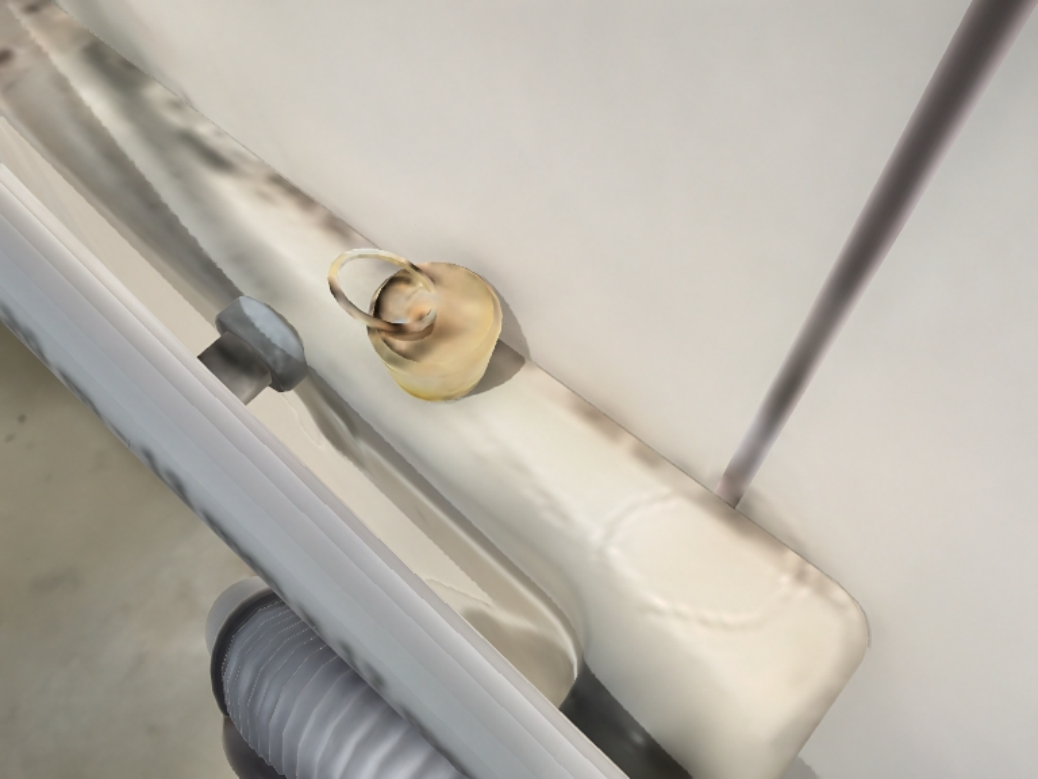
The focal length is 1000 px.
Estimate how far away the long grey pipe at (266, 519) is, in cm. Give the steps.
Physical span ≈ 1.6 cm
Edges: (234, 552), (313, 471)
Apparent span = √((313 - 234)² + (552 - 471)²) = 113 px
Depth = focal length × physical span / apparent span = 1000 × 1.6 / 113 = 14.2 cm
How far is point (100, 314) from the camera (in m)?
0.138
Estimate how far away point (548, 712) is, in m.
0.138
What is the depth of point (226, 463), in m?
0.136
